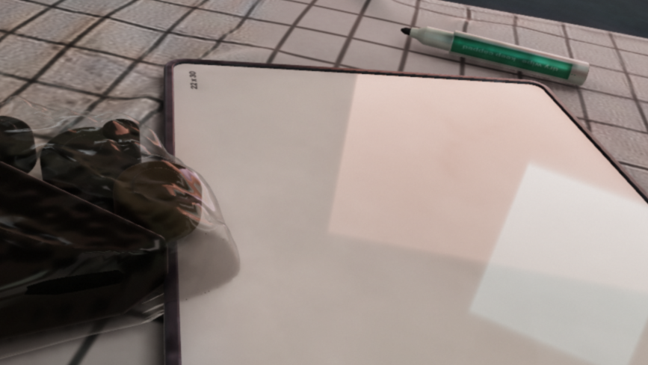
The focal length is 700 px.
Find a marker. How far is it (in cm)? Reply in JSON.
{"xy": [540, 60], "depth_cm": 44.8}
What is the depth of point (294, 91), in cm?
36.8
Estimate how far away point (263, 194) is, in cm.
28.8
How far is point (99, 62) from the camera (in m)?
0.378
